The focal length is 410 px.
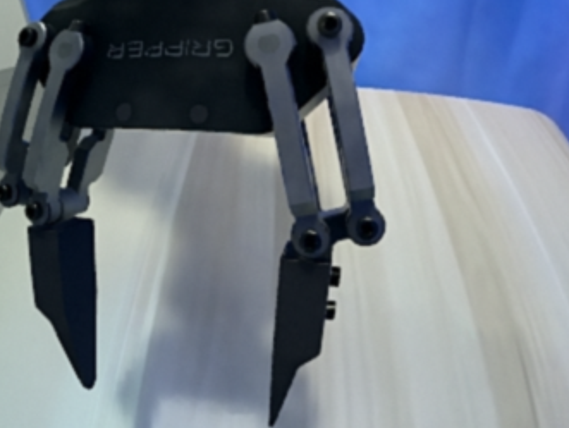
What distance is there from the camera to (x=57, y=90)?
8.8 centimetres

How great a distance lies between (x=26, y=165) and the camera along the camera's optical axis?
9.2 cm

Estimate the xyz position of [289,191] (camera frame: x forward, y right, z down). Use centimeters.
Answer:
(8.6, 0.1, -0.5)

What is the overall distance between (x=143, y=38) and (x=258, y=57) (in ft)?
0.105

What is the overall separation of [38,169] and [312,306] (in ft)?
0.261

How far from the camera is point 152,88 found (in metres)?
0.092

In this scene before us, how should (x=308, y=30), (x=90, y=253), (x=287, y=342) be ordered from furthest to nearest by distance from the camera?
(x=90, y=253), (x=287, y=342), (x=308, y=30)

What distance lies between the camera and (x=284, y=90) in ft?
0.272

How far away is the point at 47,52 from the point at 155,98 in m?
0.036

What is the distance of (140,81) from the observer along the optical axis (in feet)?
0.301

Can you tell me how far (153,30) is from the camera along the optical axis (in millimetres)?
89

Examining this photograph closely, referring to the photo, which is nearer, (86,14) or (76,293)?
(86,14)

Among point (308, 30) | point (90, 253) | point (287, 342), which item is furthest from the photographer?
point (90, 253)

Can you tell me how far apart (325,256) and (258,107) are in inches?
1.59

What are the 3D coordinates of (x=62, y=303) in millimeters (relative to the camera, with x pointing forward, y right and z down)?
(107, -67, 26)

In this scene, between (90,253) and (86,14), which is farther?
(90,253)

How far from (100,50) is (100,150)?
0.125 ft

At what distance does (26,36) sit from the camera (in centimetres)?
8.5

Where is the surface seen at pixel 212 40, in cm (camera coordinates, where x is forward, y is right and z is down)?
(8.9, -1.7, -4.1)

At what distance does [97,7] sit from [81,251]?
73mm

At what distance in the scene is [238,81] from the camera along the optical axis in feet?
0.294

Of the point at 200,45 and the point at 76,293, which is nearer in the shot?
the point at 200,45

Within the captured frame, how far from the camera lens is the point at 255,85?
0.293 ft
